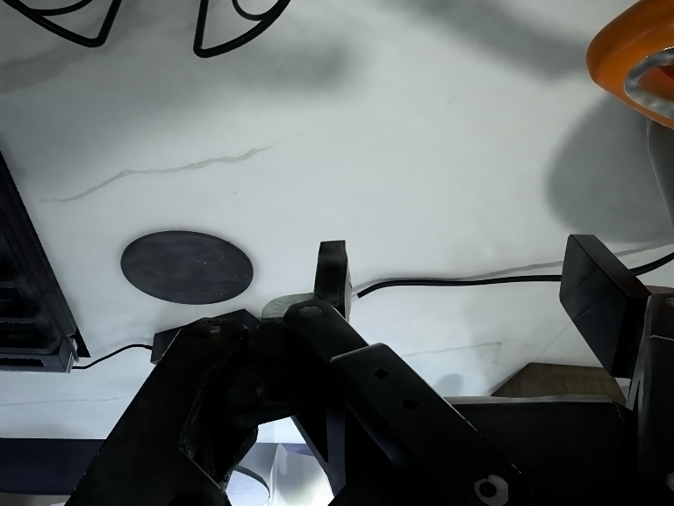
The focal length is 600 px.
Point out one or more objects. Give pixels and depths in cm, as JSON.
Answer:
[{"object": "dark grey disc", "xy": [186, 278], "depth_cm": 52.3}, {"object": "wire coaster holder", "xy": [264, 22], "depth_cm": 23.1}, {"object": "gas stovetop", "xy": [19, 309], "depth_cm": 52.6}]

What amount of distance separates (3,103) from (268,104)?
16.1 centimetres

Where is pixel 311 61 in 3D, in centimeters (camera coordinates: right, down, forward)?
(-1.5, -11.1, 34.6)

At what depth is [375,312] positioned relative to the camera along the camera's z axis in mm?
599

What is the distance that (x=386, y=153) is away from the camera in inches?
16.17

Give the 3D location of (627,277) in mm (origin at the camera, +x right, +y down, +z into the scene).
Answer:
(68, 6, 140)

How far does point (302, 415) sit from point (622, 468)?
6.4cm

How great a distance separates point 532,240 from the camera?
1.650 feet

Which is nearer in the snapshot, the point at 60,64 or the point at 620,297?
the point at 620,297

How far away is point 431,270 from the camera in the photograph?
1.761 ft

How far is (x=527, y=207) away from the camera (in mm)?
466

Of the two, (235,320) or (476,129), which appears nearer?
(235,320)

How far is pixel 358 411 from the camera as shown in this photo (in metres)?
0.10

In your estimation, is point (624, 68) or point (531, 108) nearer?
point (624, 68)

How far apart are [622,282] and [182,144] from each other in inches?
12.60

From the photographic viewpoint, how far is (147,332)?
2.032ft

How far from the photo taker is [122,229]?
0.47m

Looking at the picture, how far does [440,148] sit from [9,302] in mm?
397
